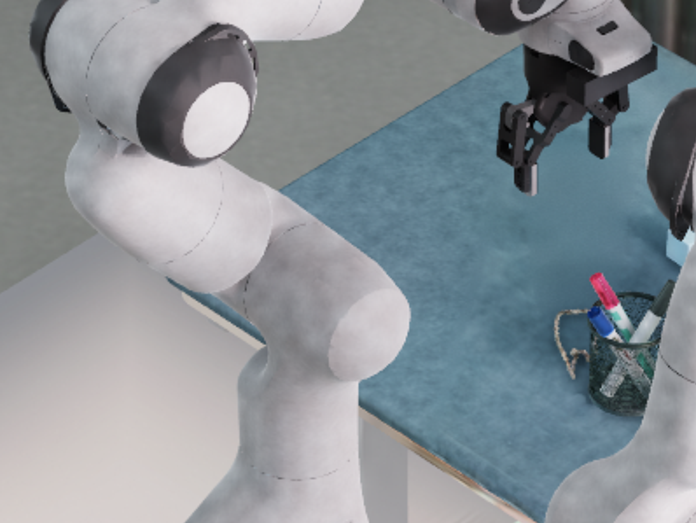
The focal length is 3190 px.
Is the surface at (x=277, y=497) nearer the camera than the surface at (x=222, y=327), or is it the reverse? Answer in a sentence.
Of the surface at (x=277, y=497) and the surface at (x=222, y=327), the shallower in depth is the surface at (x=277, y=497).
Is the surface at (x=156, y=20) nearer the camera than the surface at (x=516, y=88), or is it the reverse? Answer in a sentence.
Of the surface at (x=156, y=20) and the surface at (x=516, y=88), the shallower in depth is the surface at (x=156, y=20).
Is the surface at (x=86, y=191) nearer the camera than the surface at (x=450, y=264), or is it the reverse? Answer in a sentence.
Of the surface at (x=86, y=191) and the surface at (x=450, y=264), the shallower in depth is the surface at (x=86, y=191).
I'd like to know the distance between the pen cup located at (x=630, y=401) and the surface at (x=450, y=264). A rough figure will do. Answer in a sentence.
The straight-line distance between the pen cup located at (x=630, y=401) and the surface at (x=450, y=264) is 29cm.
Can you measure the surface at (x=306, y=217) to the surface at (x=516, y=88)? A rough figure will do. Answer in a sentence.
The straight-line distance between the surface at (x=306, y=217) and the surface at (x=516, y=88) is 88cm.
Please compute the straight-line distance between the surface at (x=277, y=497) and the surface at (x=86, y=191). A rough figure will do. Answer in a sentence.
The surface at (x=277, y=497) and the surface at (x=86, y=191) are 45cm apart.
